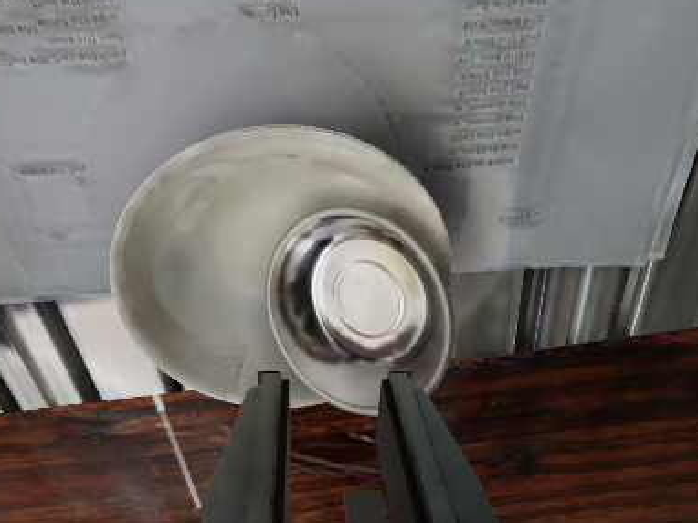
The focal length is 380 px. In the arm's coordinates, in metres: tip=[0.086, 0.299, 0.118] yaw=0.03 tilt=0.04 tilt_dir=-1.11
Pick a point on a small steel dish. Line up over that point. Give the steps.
Small steel dish: pixel (362, 330)
Spot straight below the gripper: (318, 264)
Error right in the image ≈ 0.015 m
Error up in the image ≈ -0.016 m
Image right, in the arm's axes = (cos(yaw), sin(yaw)) = (cos(0.03), sin(0.03)) = (1.000, 0.030)
Image up, in the arm's axes = (-sin(yaw), cos(yaw)) = (-0.030, 1.000)
Move = error right × image right + error up × image up = 0.015 × (1.000, 0.030) + (-0.016) × (-0.030, 1.000) = (0.015, -0.016) m
Target = tip + move = (0.086, 0.299) + (0.015, -0.016) = (0.101, 0.283) m
Length of the move = √(0.015² + (-0.016)²) = 0.022 m
Lined up before the move (within 0.02 m)? 0.022 ≥ 0.02, so no
